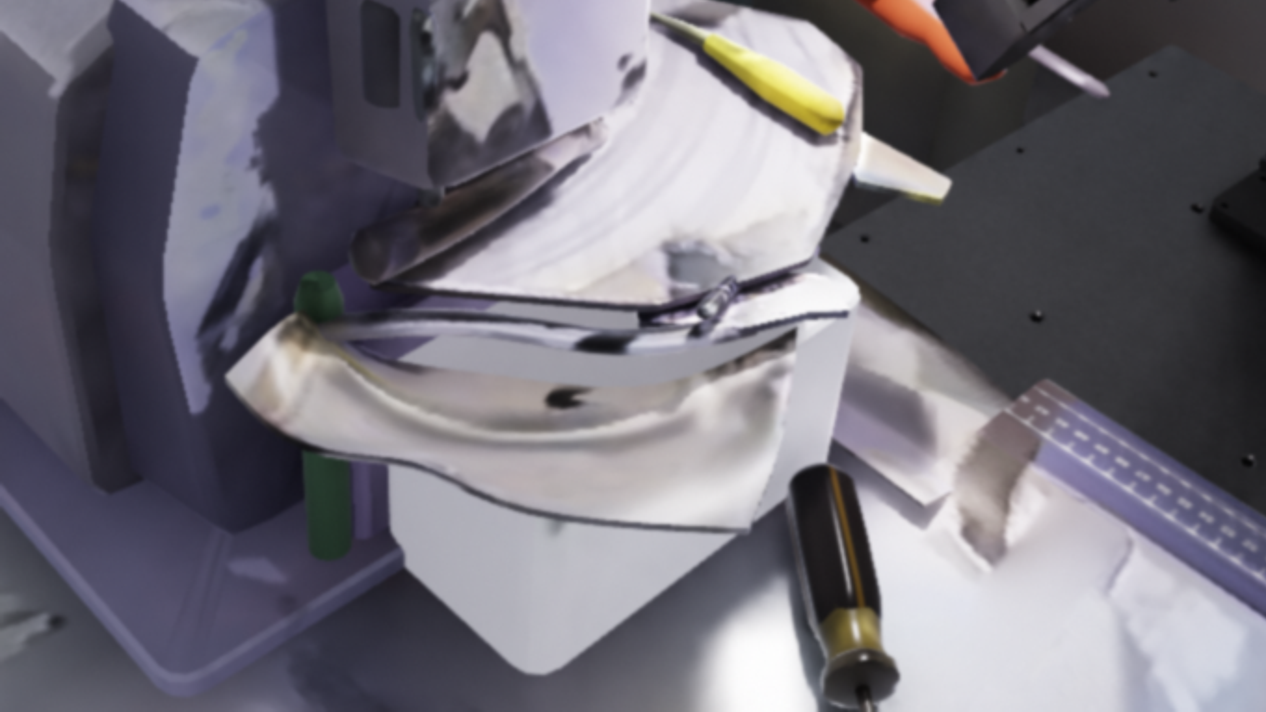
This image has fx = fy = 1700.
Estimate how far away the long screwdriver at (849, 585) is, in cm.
60.4
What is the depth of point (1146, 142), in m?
1.470
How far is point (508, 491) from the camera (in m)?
0.494
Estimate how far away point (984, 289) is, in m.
1.296
